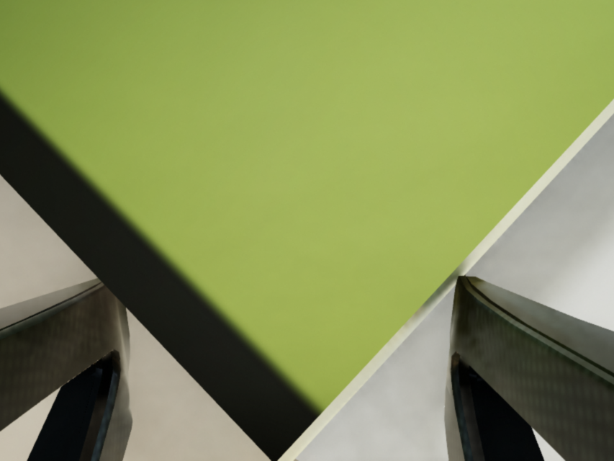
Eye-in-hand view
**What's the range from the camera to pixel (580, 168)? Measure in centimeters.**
14.6 cm

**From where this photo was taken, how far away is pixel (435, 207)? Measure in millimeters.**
80 mm

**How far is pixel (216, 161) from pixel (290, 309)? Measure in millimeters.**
22 mm

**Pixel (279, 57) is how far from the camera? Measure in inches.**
3.5 in

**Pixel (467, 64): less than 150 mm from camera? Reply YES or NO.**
YES

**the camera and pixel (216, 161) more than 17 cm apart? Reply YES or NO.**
NO

